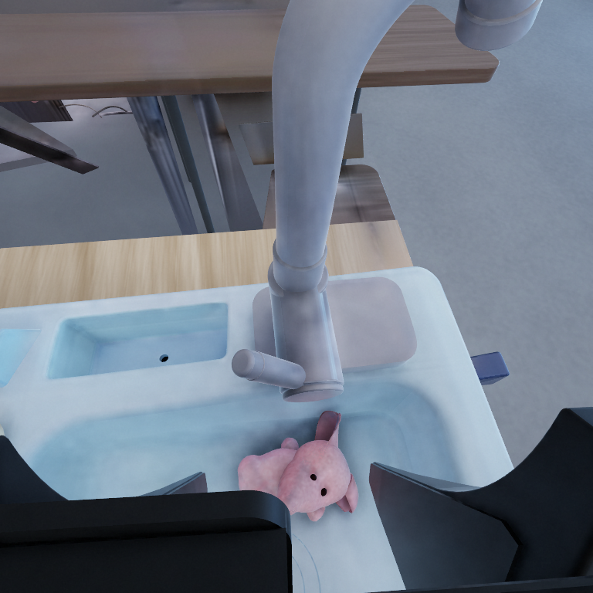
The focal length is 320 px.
Query: Does point column 581, row 447 or the grey faucet handle @ column 276, row 371 sit farther from the camera?
Result: The grey faucet handle @ column 276, row 371
Query: What depth would a depth sensor at the camera report for the grey faucet spout @ column 316, row 89?
Result: Roughly 2.5 inches
Query: Quick one: point column 469, row 440 or point column 418, row 452, which is farther out from the camera?
Result: Point column 418, row 452
